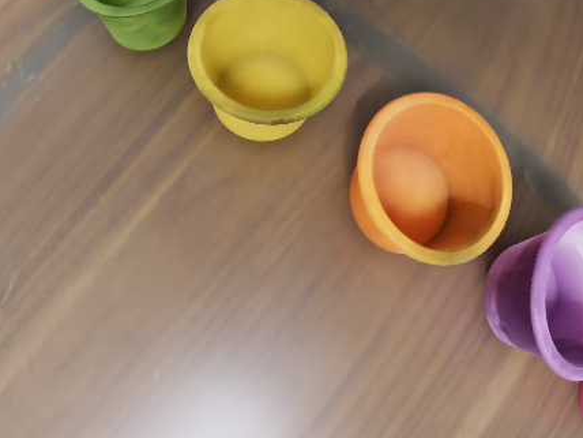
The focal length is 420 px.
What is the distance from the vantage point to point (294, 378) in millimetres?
157

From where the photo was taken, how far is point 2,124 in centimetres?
15.5

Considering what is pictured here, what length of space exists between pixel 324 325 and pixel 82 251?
100mm

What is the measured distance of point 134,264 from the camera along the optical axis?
156 millimetres

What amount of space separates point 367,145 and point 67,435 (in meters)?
0.160

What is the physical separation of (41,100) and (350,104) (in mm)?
138

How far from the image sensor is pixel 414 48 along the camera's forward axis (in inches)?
7.43

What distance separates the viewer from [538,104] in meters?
0.195

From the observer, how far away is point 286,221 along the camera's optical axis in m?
0.167

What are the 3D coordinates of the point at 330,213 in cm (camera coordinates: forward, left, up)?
(17.0, -1.6, 0.2)

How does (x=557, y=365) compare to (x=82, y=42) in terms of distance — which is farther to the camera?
(x=82, y=42)

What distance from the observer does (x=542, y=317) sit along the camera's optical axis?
12.5cm

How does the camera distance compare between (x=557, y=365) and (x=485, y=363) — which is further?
(x=485, y=363)

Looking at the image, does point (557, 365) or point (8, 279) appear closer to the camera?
point (557, 365)

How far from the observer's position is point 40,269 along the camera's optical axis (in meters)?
0.149

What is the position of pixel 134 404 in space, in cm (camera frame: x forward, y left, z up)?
(14.7, 5.9, -7.4)

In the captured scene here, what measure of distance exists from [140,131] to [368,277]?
0.361 feet

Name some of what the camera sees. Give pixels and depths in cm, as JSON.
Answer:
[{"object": "yellow stacking cup", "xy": [251, 57], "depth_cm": 17.4}, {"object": "purple stacking cup", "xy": [565, 299], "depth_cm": 17.1}, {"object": "orange stacking cup", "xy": [413, 154], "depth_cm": 17.7}]
